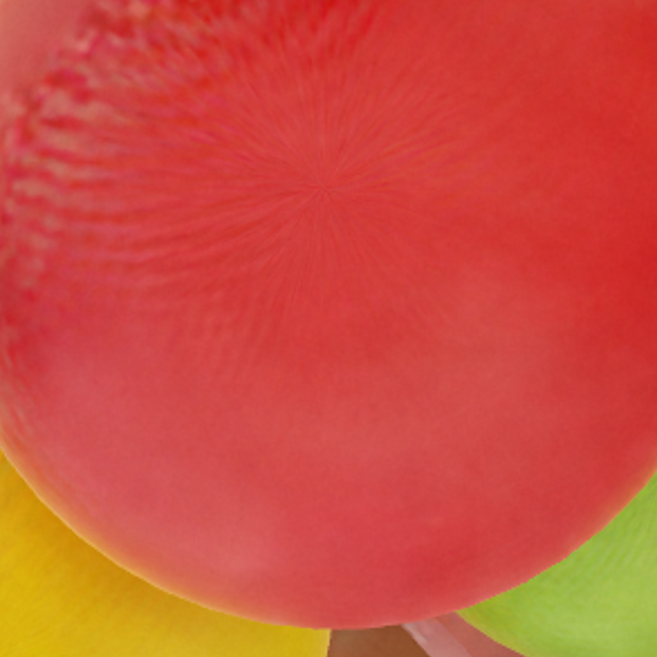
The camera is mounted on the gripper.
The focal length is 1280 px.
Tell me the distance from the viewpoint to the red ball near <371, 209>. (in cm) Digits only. 8.2
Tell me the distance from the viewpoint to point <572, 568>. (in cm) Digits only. 14.2
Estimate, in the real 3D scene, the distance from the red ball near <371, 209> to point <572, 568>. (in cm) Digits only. 7.3
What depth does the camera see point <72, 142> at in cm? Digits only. 8.7
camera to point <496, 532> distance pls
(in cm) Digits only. 9.4
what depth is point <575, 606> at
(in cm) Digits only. 14.5
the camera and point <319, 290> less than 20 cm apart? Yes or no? yes
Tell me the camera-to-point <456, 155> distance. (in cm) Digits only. 8.3
